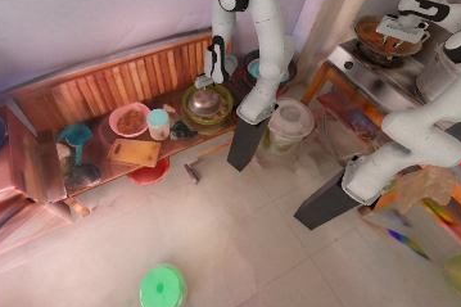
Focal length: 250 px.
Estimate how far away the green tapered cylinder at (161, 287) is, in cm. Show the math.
Actual size ≈ 26.0 cm
Opposite edges: (140, 287), (186, 287)
Size in the image = 186 - 140 = 46 px
Distance from the camera = focal length × actual size / size in the image = 250 × 26.0 / 46 = 141.3 cm
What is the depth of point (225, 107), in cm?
172.6
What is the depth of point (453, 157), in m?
0.824
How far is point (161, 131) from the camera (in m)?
1.539
